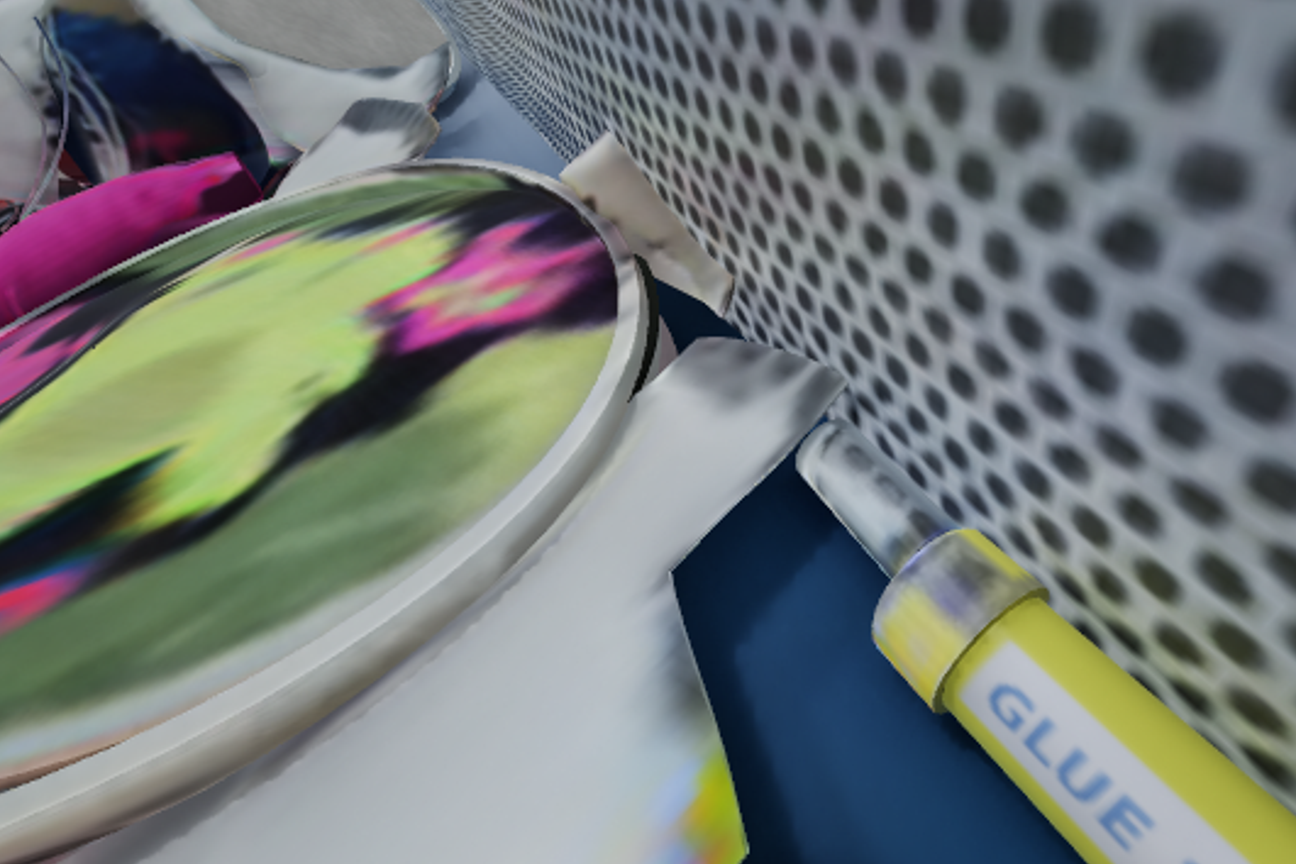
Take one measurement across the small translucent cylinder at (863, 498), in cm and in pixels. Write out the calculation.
True size ≈ 1.8 cm
Edge pixels: (839, 520), (899, 468)
Size in the image = sqrt((899 - 839)^2 + (520 - 468)^2) = 79 px
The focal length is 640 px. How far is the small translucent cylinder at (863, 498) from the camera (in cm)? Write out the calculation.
Depth = focal length * true size / size in the image = 640 * 1.8 / 79 = 14.6 cm
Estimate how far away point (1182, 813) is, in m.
0.083
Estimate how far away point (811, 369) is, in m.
0.156
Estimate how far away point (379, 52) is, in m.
0.427
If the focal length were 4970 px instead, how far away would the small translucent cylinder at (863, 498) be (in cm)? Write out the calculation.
Depth = focal length * true size / size in the image = 4970 * 1.8 / 79 = 113.2 cm
